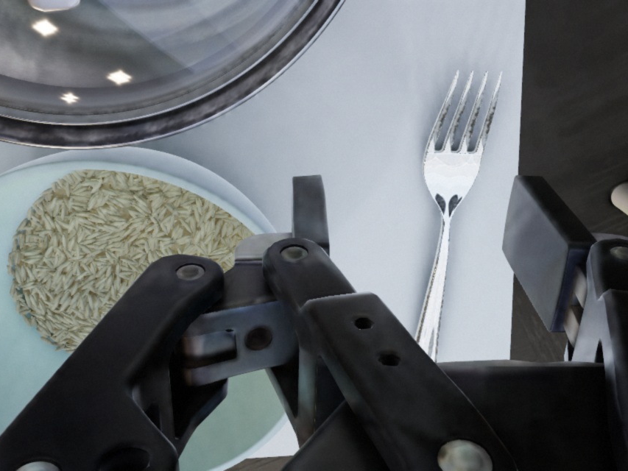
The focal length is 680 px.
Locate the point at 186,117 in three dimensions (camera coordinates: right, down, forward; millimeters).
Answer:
(-36, -33, 191)

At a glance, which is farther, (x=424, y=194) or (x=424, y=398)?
(x=424, y=194)

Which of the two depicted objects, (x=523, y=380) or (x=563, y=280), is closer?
(x=523, y=380)

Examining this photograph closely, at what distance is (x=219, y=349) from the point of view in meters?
0.12

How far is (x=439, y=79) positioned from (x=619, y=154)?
788 millimetres

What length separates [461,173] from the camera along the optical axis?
1.000 ft

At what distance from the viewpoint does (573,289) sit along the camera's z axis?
0.450ft

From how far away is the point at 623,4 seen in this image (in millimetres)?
878

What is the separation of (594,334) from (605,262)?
1.8cm

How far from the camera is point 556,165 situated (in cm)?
98.2

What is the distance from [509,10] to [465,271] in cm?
12.2

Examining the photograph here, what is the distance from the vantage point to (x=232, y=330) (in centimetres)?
12.3

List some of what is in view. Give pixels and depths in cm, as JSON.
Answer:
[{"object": "silver utensil", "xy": [456, 174], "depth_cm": 30.5}]

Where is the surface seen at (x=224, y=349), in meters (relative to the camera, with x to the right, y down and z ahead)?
(-0.016, 0.021, 0.124)

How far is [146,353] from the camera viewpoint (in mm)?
97

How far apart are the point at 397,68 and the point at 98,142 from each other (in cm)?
14.1

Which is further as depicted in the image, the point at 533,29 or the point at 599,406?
the point at 533,29

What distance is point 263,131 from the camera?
297mm
